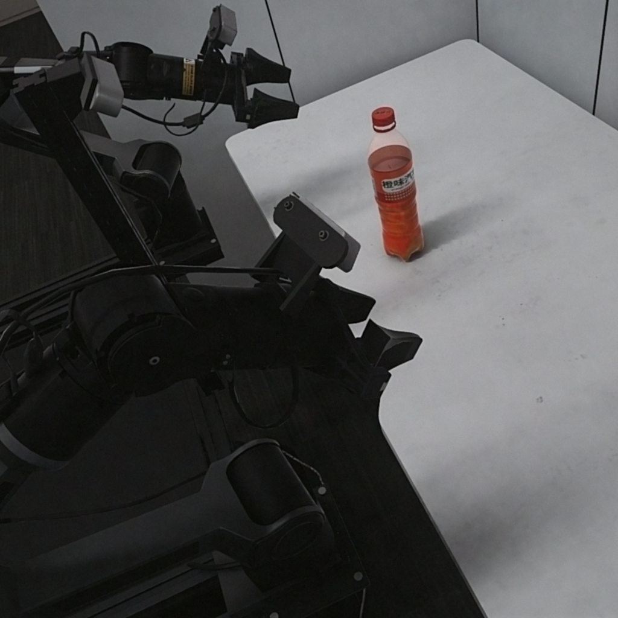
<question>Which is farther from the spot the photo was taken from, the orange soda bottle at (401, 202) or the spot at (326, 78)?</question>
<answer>the spot at (326, 78)</answer>
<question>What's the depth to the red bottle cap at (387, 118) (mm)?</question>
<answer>798 mm</answer>
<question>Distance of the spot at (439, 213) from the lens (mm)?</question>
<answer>1023 mm</answer>
